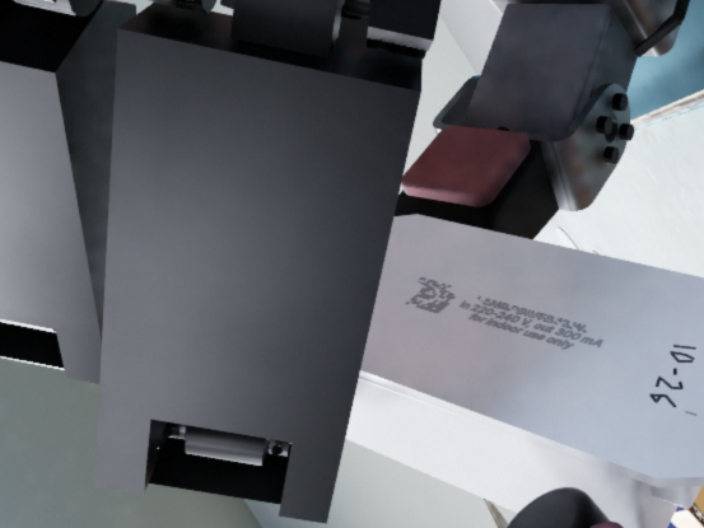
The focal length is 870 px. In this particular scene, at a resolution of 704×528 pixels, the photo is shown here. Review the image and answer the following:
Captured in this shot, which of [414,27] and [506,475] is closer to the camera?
[414,27]

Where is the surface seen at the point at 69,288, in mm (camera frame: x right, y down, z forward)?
(-35, 3, 111)

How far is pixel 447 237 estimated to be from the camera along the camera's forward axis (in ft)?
0.532

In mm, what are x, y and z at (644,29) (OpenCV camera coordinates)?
(66, -52, 189)

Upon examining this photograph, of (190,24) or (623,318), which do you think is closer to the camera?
(190,24)

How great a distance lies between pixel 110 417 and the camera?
0.103 metres

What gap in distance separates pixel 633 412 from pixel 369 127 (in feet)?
0.201

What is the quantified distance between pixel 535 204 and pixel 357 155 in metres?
0.100

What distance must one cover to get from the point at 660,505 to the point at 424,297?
0.167 feet

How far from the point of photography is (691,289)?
0.134m

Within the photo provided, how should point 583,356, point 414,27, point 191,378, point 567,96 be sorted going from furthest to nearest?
point 567,96 > point 583,356 > point 191,378 > point 414,27

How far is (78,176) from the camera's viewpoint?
97 mm

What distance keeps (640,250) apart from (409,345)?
1.009m

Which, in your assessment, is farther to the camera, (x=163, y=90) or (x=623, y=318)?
(x=623, y=318)

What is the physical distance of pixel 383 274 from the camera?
0.521 ft

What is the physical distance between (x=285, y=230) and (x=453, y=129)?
103 millimetres

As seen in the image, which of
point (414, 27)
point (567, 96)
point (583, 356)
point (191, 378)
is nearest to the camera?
point (414, 27)

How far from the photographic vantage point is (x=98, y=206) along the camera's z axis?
106mm

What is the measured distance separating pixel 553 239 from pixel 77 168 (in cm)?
173.5

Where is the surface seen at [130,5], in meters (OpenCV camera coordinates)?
(-0.025, -0.029, 0.101)

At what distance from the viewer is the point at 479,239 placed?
0.159m

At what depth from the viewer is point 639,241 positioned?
1.062m

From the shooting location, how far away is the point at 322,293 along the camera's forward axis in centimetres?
9.2
